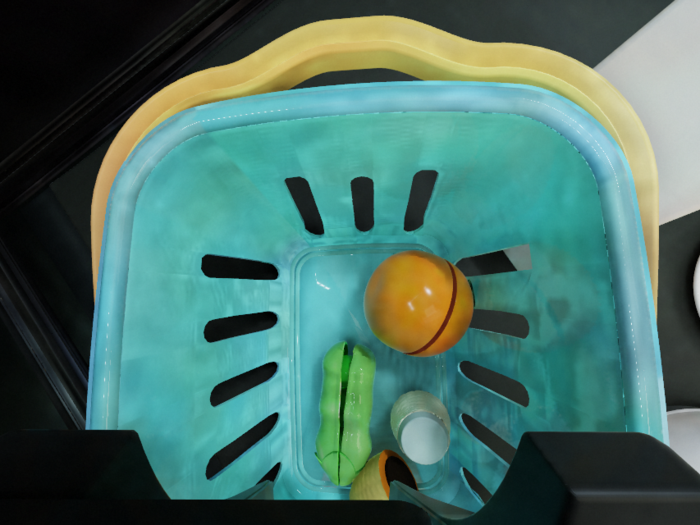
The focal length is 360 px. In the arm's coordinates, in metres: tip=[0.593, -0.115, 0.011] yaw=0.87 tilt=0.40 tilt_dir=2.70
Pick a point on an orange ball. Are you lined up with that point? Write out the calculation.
Orange ball: pixel (415, 303)
Spot straight below the gripper: (344, 425)
Gap right in the picture ≈ 0.038 m
Gap up in the picture ≈ 0.074 m
Picture right, in the arm's axes = (cos(yaw), sin(yaw)) = (cos(0.87), sin(0.87)) = (0.645, 0.764)
Picture up, in the arm's axes = (-sin(yaw), cos(yaw)) = (-0.764, 0.645)
Move = gap right × picture right + gap up × picture up = 0.038 × (0.645, 0.764) + 0.074 × (-0.764, 0.645) = (-0.032, 0.077) m
New position = tip + move = (0.593, -0.115) + (-0.032, 0.077) = (0.561, -0.038) m
Distance to move = √((-0.032)² + 0.077²) = 0.083 m
Lined up (within 0.02 m)? 0.083 ≥ 0.02, so no
